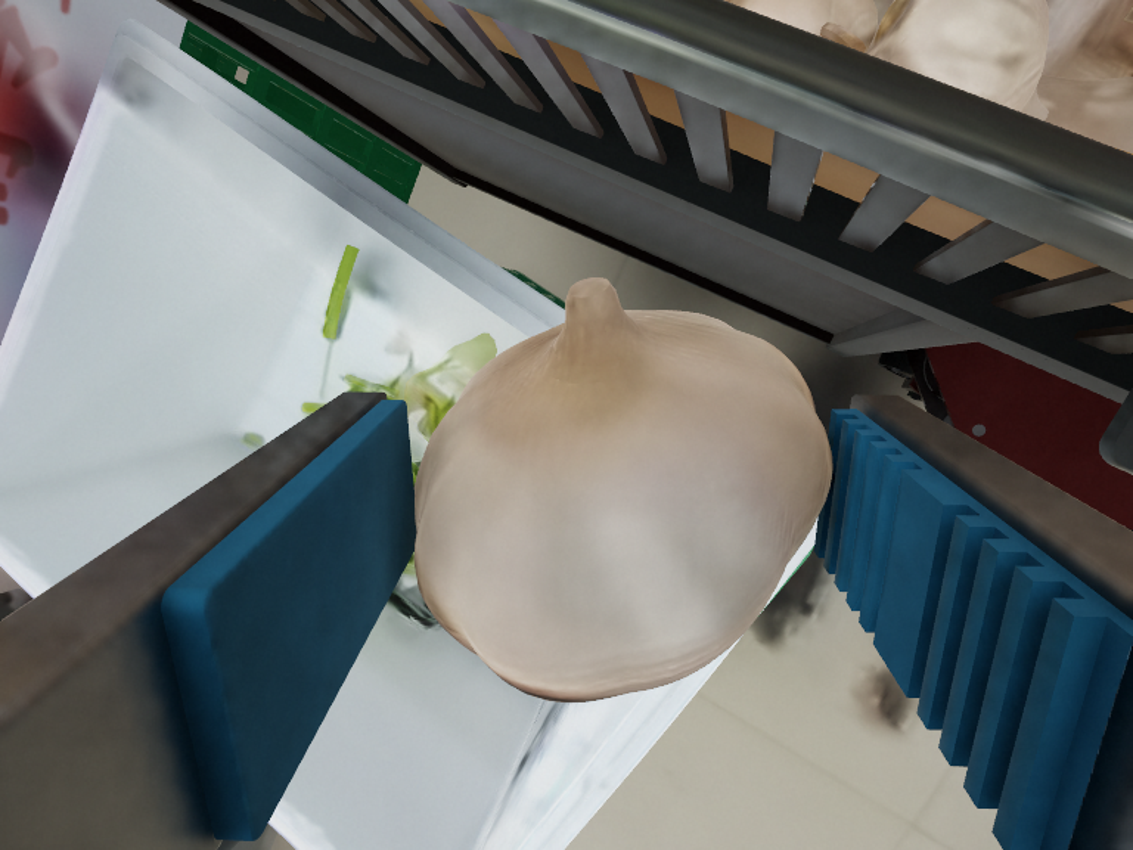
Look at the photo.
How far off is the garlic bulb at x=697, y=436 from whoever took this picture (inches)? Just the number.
2.8

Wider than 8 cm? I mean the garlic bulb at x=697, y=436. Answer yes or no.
no

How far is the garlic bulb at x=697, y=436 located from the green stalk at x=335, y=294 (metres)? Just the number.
0.750

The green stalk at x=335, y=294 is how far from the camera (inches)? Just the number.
29.5

